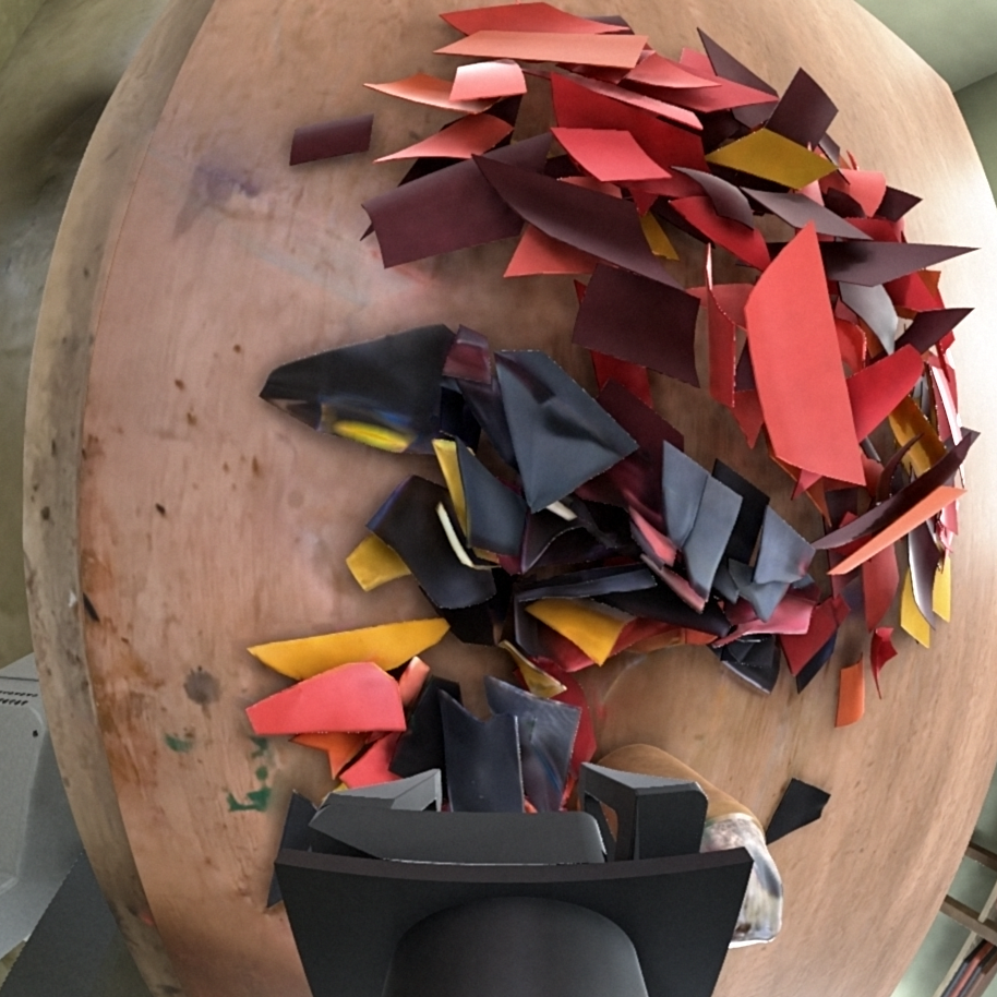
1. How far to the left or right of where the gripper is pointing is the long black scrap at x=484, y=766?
Probably 1cm to the left.
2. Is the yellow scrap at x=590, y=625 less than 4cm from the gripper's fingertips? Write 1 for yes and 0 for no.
0
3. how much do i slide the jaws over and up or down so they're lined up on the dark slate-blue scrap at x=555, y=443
Move 2cm to the right and 13cm up to align with the dark slate-blue scrap at x=555, y=443.
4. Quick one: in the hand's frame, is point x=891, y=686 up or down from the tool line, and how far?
The up/down move of the end effector in its own frame that lines it up with point x=891, y=686 is 3cm down.
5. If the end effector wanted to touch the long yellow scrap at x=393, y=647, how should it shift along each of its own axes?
In the tool frame, the offset from the fingertips to the long yellow scrap at x=393, y=647 is 5cm to the left, 5cm up and 3cm forward.
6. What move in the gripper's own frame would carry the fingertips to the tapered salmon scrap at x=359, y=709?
6cm to the left, 2cm up and 2cm forward.
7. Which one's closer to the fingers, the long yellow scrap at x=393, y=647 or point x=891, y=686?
Pretty sure it's the long yellow scrap at x=393, y=647.
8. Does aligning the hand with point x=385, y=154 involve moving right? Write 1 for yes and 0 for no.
0
